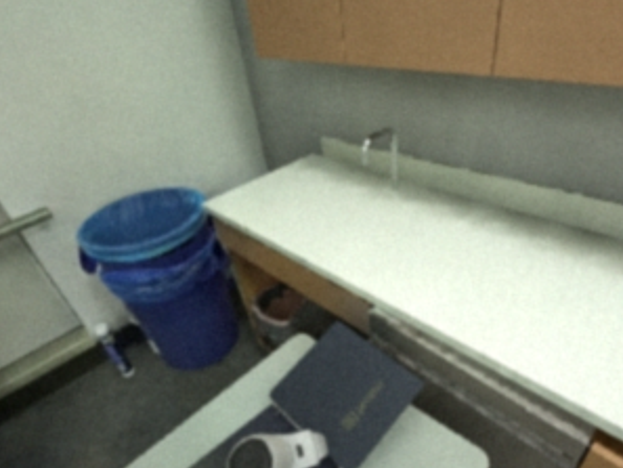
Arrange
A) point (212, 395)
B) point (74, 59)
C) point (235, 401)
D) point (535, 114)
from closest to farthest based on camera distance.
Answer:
point (235, 401) → point (535, 114) → point (74, 59) → point (212, 395)

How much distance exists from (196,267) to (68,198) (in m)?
0.67

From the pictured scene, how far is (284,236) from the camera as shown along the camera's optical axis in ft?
4.68

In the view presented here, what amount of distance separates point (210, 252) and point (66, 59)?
3.111ft

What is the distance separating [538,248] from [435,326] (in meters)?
0.44

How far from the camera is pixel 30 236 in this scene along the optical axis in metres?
1.81

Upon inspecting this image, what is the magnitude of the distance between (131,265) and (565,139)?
1589mm

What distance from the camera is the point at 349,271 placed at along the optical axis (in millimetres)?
1191

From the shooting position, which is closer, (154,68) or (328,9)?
(328,9)

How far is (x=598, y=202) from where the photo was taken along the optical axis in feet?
3.74

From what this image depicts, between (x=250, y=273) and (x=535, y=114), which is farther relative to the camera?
(x=250, y=273)

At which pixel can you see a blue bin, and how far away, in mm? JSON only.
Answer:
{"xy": [166, 275], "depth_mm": 1695}

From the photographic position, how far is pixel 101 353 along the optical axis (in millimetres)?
2174

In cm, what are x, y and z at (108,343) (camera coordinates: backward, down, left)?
(-197.6, 55.2, 100.1)

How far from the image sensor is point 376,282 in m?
1.13

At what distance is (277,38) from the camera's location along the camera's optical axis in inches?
55.98

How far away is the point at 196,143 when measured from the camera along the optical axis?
2.18 meters

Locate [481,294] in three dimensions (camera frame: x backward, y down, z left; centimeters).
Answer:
(-102.0, 16.3, -44.0)
